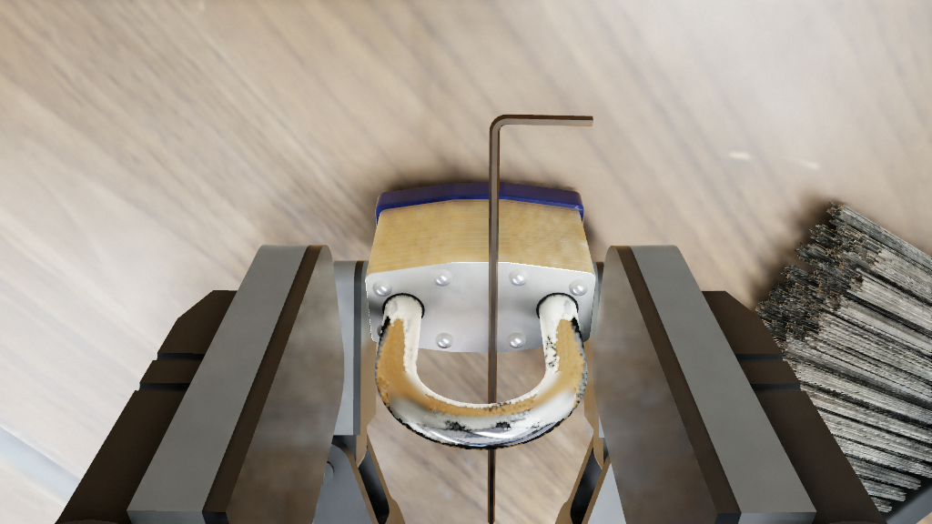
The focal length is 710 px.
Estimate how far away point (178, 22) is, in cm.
15.9
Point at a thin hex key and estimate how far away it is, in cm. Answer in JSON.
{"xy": [499, 125], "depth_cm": 12.9}
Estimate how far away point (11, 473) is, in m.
0.24
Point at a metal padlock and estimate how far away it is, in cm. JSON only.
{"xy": [450, 229], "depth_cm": 16.0}
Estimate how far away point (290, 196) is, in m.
0.18
